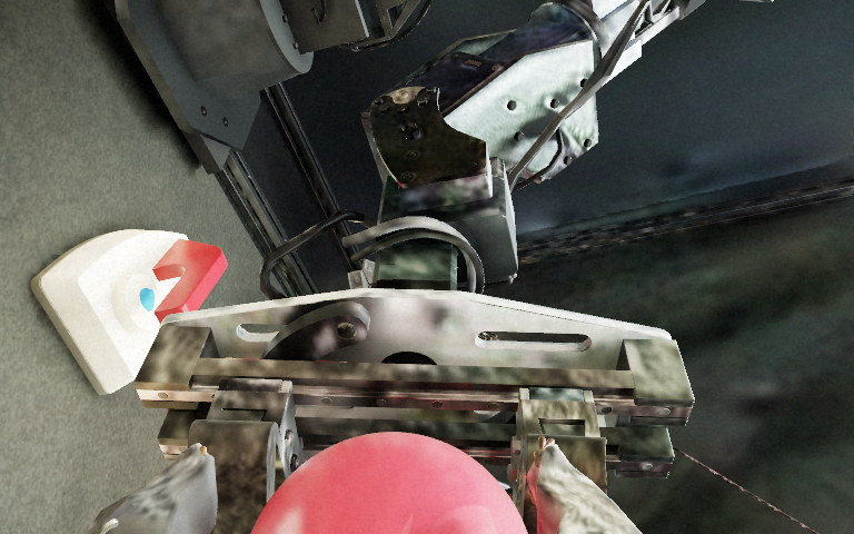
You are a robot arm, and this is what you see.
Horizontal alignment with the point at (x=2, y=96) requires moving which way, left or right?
left

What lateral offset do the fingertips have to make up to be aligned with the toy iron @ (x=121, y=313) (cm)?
16.3cm left

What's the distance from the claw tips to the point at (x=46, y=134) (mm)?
374mm

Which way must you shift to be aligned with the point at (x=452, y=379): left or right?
right

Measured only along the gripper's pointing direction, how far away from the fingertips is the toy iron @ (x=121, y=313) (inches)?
8.1in

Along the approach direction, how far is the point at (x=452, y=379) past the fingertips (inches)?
1.9in

